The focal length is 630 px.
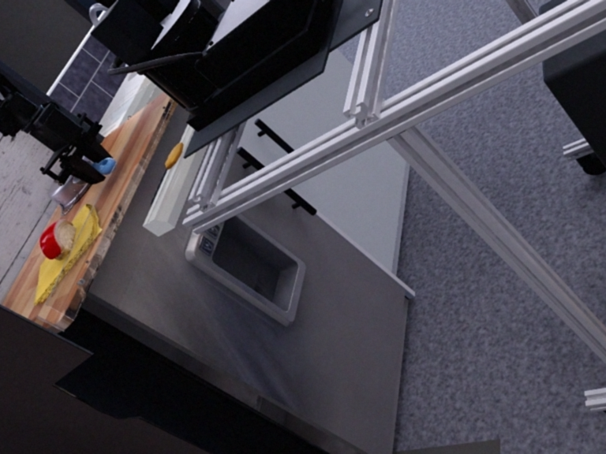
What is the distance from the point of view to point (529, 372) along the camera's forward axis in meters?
0.932

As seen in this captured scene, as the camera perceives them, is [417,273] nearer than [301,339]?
No

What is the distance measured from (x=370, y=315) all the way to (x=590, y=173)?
1.462 feet

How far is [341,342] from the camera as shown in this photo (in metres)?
1.000

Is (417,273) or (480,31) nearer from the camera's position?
(417,273)

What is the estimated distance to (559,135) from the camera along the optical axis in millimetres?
1170

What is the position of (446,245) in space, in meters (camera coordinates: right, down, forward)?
(0.280, 0.036, 1.218)

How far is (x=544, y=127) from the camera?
1213 millimetres

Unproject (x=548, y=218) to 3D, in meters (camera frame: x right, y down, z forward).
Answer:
(0.425, -0.014, 1.075)

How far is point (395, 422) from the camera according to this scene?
3.472 feet

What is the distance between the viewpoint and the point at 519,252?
0.556m

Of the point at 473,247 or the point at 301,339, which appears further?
the point at 473,247

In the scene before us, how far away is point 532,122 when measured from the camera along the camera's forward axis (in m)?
1.245

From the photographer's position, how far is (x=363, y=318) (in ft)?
3.486

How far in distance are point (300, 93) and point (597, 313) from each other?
0.656m

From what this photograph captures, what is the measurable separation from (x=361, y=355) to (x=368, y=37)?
2.049 ft

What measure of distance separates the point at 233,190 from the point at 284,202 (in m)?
0.422
